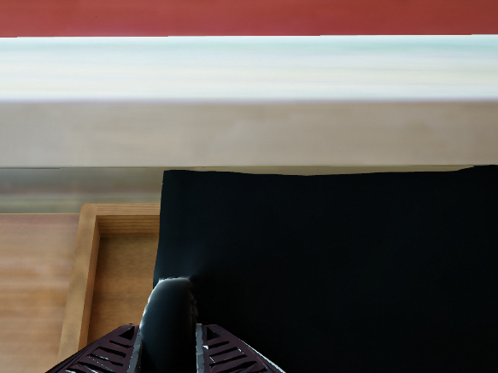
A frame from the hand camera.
How far off is the wooden tray wall at (124,226) from the hand's fingertips?
A. 0.388 meters
B. 0.061 meters
C. 0.113 meters
D. 0.209 meters
D
